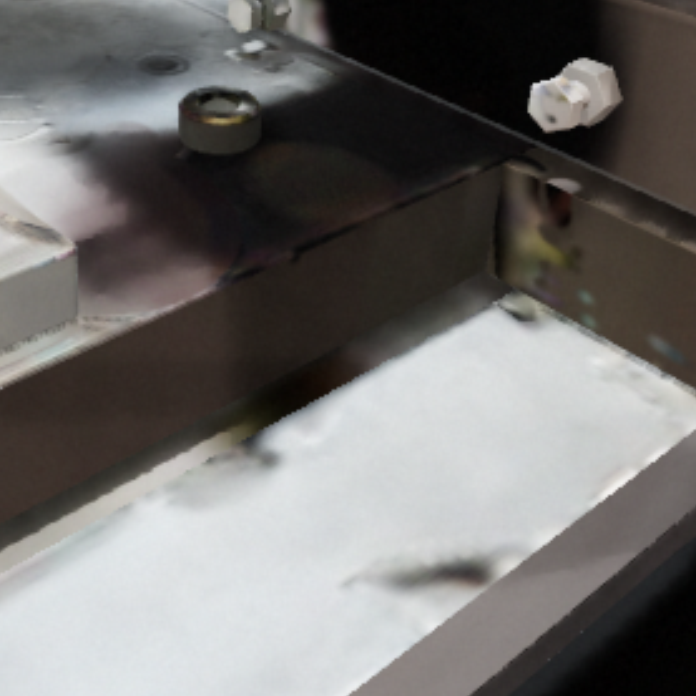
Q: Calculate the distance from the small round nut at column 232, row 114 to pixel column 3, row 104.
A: I get 6.0 centimetres.
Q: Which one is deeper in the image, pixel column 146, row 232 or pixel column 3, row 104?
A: Pixel column 3, row 104 is the farther one.
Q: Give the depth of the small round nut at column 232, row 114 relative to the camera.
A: 23.9 centimetres.
